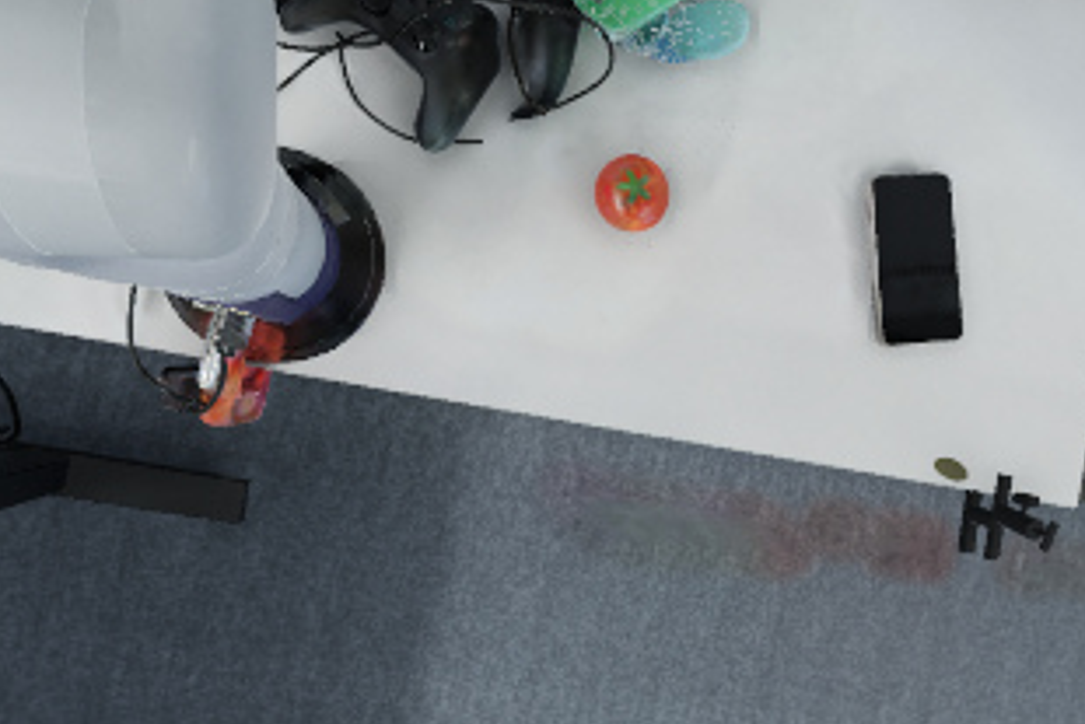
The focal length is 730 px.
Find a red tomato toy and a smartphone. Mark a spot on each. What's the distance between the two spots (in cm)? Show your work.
Red tomato toy: pixel (635, 190), depth ≈ 55.0 cm
Smartphone: pixel (929, 243), depth ≈ 64.5 cm
Difference across the image ≈ 27.0 cm
Depth difference = 64.5 − 55.0 = 9.5 cm
Distance = √(difference across the image² + depth difference²) = √(27.0² + 9.5²) = 28.6 cm
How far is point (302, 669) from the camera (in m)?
1.263
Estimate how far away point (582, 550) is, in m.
1.355
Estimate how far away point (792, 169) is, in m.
0.631
